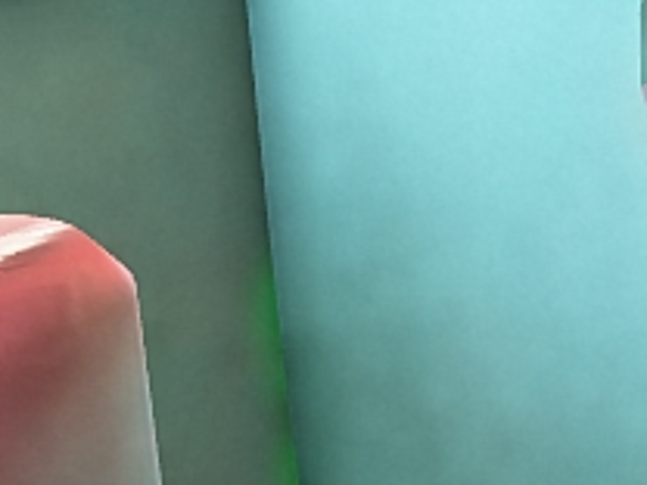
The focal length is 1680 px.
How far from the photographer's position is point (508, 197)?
0.43 m

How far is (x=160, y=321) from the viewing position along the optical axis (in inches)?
19.24

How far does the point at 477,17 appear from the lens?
1.375 ft

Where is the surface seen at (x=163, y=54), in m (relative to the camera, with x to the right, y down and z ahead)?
(-0.044, -0.052, 0.468)

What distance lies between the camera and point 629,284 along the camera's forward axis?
1.343ft

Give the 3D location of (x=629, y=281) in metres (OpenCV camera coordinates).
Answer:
(0.075, 0.010, 0.409)

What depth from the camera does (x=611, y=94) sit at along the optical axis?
39.5cm

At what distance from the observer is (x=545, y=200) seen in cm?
42.1

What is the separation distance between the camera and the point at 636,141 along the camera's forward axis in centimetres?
39.4

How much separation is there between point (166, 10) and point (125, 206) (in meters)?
0.06

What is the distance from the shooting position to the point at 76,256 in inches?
6.96

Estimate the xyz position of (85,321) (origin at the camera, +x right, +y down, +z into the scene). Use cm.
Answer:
(-2.4, 0.8, 16.9)

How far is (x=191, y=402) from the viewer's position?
0.50 meters
